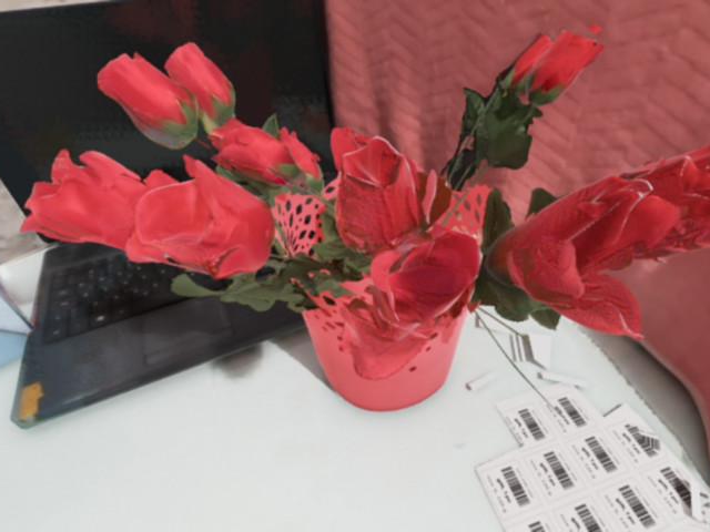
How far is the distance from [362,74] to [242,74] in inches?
5.59

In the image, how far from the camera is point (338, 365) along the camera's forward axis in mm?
327

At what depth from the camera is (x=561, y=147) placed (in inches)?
13.84

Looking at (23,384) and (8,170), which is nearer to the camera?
(23,384)

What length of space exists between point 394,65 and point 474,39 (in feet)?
0.357

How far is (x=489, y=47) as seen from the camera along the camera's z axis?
0.357m

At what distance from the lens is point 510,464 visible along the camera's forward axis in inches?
12.59

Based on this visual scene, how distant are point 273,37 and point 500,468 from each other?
50.4 cm

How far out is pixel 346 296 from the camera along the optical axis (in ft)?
1.394

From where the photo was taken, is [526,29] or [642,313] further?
[642,313]

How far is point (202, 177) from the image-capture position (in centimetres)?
13.6

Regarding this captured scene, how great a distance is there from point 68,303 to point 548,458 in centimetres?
48.3

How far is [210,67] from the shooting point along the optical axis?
30.1 centimetres

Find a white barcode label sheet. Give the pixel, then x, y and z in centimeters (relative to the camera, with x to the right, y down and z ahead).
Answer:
(618, 463), at (20.5, 15.3, 31.2)

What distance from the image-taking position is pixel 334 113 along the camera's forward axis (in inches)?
22.07

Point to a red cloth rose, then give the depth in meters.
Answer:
(60,205), 0.166 meters

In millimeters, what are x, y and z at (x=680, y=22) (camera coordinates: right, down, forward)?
(205, -153, 251)

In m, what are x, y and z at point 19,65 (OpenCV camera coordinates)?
(-0.324, -0.195, 0.430)
